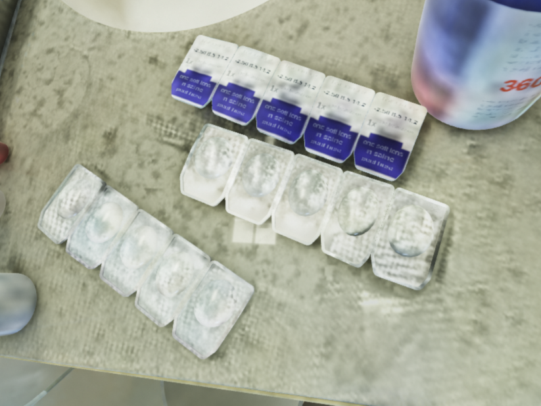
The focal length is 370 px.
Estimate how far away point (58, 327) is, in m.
0.221
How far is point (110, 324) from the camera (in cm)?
21.6
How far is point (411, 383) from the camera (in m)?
0.178
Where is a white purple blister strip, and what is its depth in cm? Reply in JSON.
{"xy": [276, 104], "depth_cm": 21.0}
